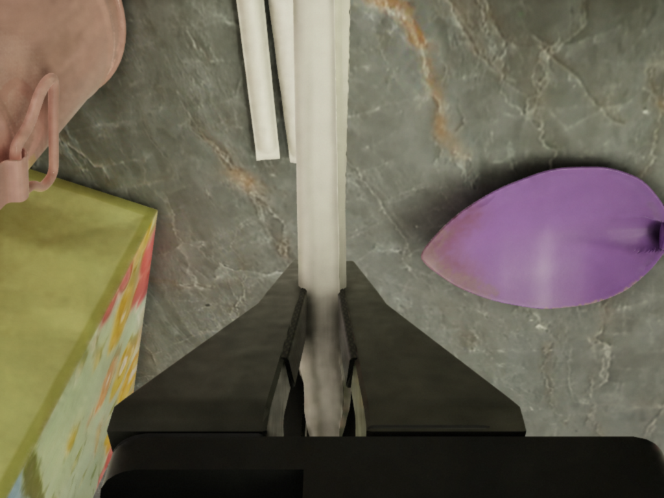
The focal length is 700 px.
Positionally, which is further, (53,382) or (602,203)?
(602,203)

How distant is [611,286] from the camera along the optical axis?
32.5 cm

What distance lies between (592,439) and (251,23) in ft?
0.743

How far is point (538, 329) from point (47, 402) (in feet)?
0.799

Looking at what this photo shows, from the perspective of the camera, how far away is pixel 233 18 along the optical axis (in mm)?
282

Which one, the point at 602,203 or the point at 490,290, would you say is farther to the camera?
the point at 490,290

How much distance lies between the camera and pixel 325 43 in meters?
0.135

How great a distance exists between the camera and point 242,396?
94mm

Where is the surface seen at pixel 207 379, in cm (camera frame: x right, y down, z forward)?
(-1.8, 1.8, 9.9)

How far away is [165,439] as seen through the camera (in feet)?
0.284

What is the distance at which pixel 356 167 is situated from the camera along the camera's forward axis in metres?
0.322

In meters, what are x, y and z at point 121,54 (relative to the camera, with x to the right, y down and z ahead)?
(-0.090, -0.084, 0.299)

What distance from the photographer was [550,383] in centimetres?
40.0

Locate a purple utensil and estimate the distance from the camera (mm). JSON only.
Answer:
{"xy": [519, 250], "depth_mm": 322}

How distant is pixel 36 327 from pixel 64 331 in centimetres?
1.1

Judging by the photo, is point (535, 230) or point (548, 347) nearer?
point (535, 230)

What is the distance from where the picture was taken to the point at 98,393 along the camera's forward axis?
1.157ft

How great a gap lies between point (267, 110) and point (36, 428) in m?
0.157
